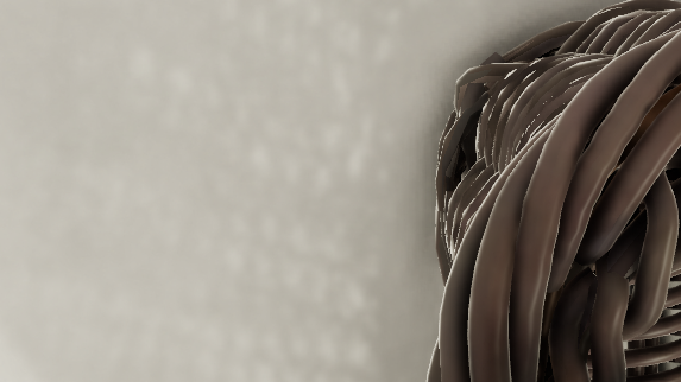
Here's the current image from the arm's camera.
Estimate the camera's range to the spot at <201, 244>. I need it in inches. Approx. 7.7 in
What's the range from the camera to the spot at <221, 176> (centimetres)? Approx. 19.3 cm
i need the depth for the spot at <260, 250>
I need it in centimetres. Approx. 19.9 cm
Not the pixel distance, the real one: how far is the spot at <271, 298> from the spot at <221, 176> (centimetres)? Approx. 2.5 cm
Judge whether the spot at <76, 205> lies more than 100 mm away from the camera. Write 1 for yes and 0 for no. 1
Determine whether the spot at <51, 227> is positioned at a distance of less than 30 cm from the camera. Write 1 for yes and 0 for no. 1
